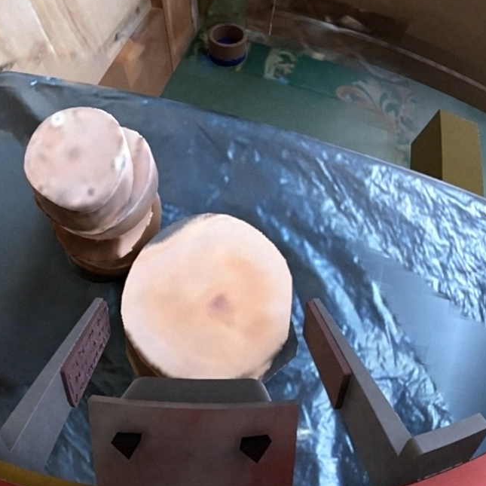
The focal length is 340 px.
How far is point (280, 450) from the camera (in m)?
0.034
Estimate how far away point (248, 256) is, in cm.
15.6
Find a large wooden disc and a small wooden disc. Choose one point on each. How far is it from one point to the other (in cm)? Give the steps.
Large wooden disc: pixel (192, 326), depth ~ 14.3 cm
Small wooden disc: pixel (84, 173), depth ~ 13.2 cm
Difference in the image plane ~ 8.1 cm
Depth difference = 14.3 - 13.2 = 1.1 cm
Distance = sqrt(difference in the image plane**2 + depth difference**2) = sqrt(8.1**2 + 1.1**2) = 8.2 cm
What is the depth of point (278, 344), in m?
0.139
